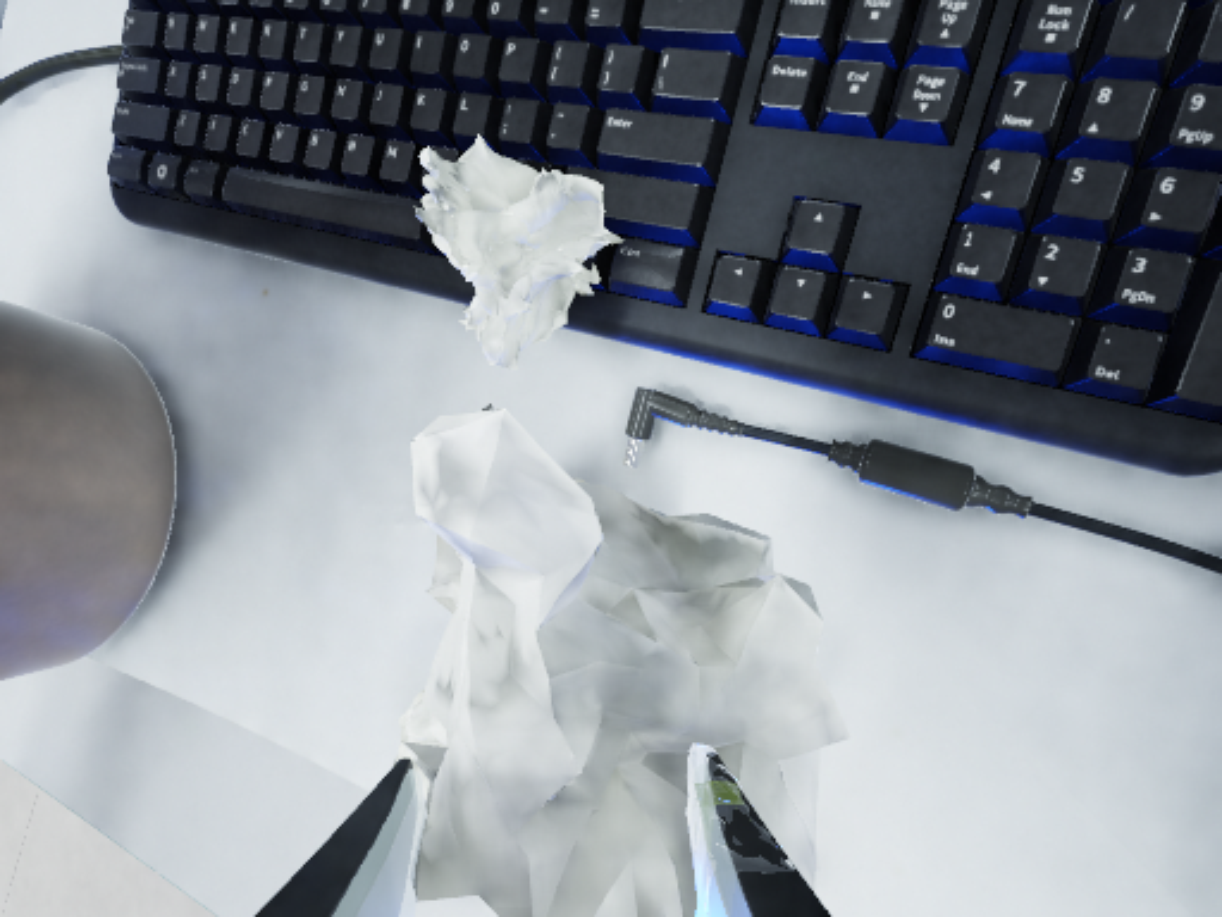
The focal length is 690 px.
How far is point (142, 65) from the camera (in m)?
0.300
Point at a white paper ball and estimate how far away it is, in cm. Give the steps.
Location: (516, 273)
Edges: (486, 143), (560, 326)
Size in pixels = √((560 − 486)² + (326 − 143)²) = 197 px
Real size ≈ 6.1 cm
Distance = focal length × real size / size in pixels = 690 × 6.1 / 197 = 21.4 cm
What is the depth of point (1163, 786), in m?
0.181
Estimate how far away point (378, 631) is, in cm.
26.9
